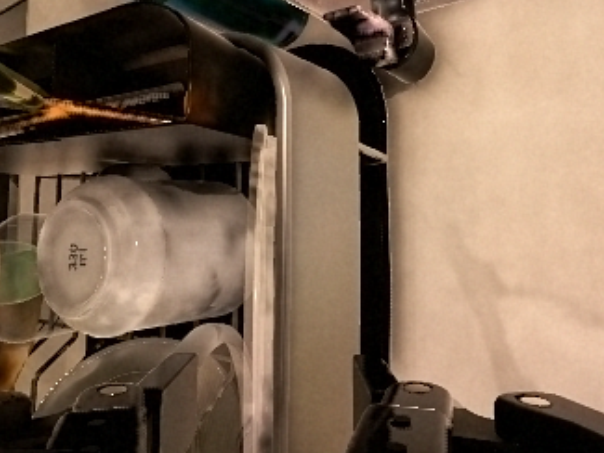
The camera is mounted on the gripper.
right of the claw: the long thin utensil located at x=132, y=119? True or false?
False

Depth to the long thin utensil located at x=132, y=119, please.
251 mm

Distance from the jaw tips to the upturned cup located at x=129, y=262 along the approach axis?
86 mm

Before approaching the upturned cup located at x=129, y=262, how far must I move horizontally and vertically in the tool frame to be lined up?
Left: 69 mm, up: 28 mm

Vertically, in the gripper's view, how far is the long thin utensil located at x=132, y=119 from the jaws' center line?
Up: 95 mm

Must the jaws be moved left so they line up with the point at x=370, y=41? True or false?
False

